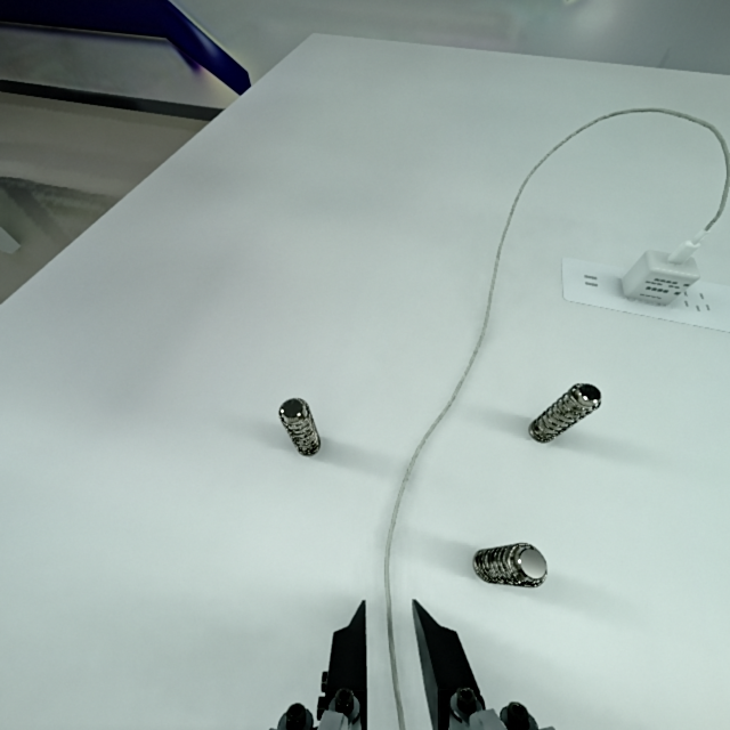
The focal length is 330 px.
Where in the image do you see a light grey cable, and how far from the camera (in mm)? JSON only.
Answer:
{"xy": [460, 383], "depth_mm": 236}

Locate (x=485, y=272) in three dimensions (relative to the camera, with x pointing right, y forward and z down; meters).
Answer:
(0.110, 0.301, -0.085)

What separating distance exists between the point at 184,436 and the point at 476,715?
8.08 inches

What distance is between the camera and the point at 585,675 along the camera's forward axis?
0.157 meters

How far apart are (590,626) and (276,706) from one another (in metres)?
0.157

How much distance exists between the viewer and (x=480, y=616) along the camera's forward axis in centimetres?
16.9

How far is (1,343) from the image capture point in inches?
10.17

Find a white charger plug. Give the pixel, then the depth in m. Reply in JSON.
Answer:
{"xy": [654, 273], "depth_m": 0.256}

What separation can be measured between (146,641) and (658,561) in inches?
10.71

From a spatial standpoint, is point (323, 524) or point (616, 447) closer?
point (323, 524)

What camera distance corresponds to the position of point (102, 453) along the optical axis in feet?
0.699

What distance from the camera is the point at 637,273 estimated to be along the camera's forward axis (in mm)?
271

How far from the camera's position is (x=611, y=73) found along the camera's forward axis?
1.807 feet

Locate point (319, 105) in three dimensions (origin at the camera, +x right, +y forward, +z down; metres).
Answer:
(-0.066, 0.485, -0.381)

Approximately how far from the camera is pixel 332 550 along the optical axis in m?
0.184

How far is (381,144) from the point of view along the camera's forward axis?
0.425m

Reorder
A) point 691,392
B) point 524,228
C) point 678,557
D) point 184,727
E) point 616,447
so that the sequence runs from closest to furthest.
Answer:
point 184,727
point 678,557
point 616,447
point 691,392
point 524,228

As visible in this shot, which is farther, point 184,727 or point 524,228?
point 524,228
